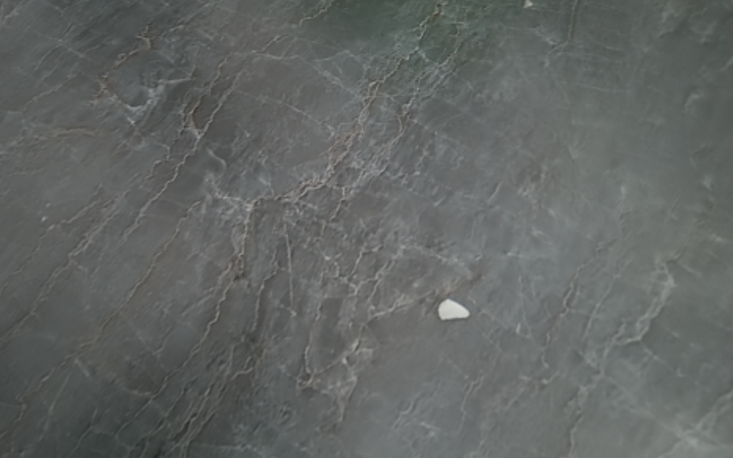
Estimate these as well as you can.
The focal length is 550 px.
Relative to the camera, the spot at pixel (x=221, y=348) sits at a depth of 22.3cm.
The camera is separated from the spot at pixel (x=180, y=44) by 27.0cm.
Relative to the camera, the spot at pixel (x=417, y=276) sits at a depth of 23.8cm.
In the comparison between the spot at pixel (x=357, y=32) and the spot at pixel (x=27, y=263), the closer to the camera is the spot at pixel (x=27, y=263).
